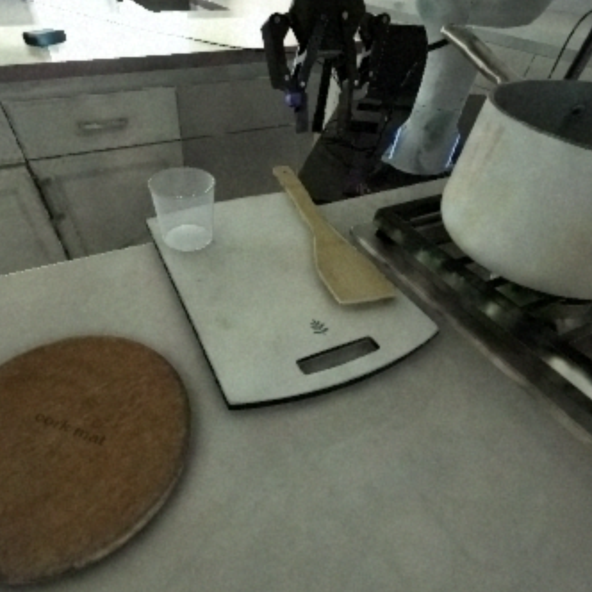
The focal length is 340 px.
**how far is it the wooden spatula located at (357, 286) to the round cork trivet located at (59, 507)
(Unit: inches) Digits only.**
12.1

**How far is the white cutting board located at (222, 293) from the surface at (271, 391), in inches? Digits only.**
4.8

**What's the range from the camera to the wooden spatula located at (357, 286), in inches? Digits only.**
14.2

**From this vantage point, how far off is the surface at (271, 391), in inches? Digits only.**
10.3

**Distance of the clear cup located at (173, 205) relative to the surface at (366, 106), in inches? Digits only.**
51.7

